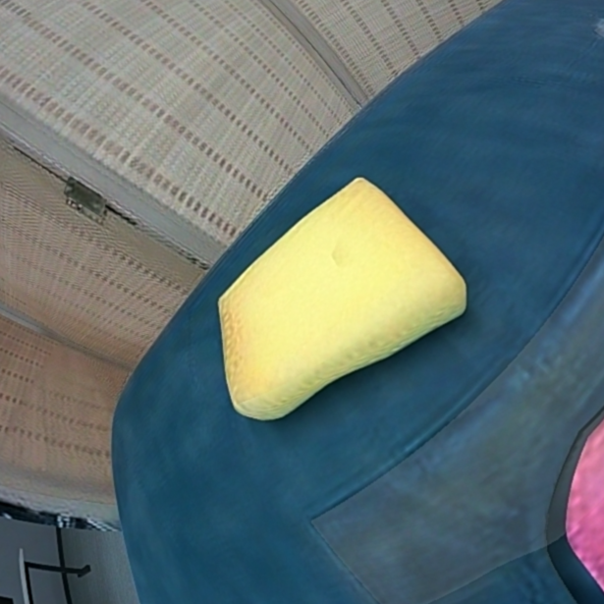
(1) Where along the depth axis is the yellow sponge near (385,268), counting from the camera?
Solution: 9.2 cm
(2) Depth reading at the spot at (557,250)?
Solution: 8.3 cm
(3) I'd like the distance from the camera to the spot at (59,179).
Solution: 20.3 cm
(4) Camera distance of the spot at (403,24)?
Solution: 40.5 cm
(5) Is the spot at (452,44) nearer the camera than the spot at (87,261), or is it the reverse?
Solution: The spot at (452,44)
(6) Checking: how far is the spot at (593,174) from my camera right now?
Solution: 7.7 cm
